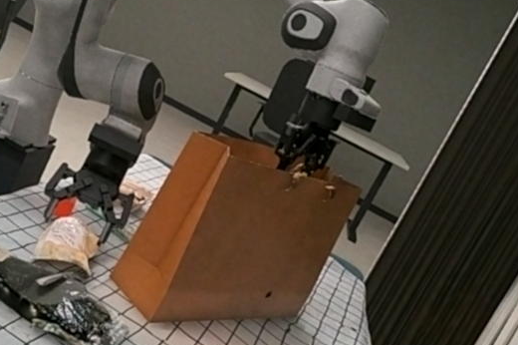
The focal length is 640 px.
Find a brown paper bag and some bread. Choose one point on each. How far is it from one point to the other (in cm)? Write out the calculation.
Brown paper bag: at (233, 224), depth ≈ 98.3 cm
Bread: at (71, 235), depth ≈ 99.7 cm
Gap across the image ≈ 25.3 cm
Depth gap = 99.7 − 98.3 = 1.4 cm
Total distance = √(gap across the image² + depth gap²) = √(25.3² + 1.4²) = 25.3 cm
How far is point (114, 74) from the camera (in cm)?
107.7
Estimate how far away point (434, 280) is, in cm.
190.9
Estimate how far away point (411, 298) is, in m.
1.966
